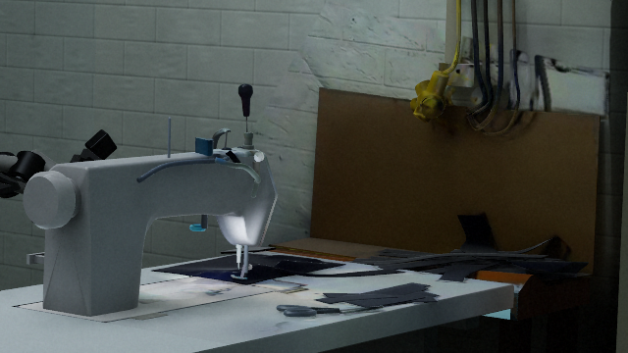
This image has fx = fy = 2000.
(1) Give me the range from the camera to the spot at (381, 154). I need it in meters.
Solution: Approx. 3.72 meters.
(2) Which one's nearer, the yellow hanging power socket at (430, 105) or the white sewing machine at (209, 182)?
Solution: The white sewing machine.
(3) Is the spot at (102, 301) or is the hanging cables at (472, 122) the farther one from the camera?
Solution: The hanging cables at (472, 122).
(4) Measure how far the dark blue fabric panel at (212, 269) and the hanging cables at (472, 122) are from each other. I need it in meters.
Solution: Approx. 0.57 meters.
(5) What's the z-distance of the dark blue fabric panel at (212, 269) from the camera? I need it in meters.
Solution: Approx. 3.33 meters.
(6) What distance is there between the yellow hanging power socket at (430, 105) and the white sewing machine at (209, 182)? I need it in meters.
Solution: Approx. 0.62 meters.
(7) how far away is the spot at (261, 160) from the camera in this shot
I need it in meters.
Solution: Approx. 3.15 meters.
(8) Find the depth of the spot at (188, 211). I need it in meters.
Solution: Approx. 3.06 meters.
